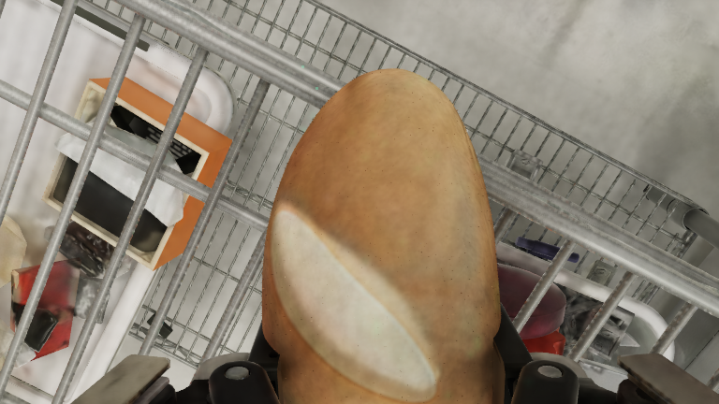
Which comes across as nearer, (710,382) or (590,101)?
(710,382)

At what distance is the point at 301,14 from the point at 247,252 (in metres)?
0.38

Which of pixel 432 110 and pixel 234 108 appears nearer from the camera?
pixel 432 110

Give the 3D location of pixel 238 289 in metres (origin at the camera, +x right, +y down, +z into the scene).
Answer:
(-0.038, 0.027, 0.191)

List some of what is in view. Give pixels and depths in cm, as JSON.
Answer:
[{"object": "brown bread loaf", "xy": [374, 195], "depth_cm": 12.9}, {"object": "dark navy rod", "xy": [539, 246], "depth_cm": 76.1}]

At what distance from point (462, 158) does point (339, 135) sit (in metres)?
0.03

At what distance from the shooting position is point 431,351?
0.13 m

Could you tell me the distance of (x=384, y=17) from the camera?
86.3cm

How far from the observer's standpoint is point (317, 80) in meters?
0.19

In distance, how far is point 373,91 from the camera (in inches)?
5.45

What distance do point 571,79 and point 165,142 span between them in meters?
0.78

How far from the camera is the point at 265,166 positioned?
937mm

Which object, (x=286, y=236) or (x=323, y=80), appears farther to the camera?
(x=323, y=80)

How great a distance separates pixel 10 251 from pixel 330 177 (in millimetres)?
590

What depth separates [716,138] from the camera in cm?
85.7

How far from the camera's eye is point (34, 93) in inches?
7.16

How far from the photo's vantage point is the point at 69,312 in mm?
652

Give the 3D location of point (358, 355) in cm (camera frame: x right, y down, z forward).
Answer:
(0.0, 3.3, 13.0)
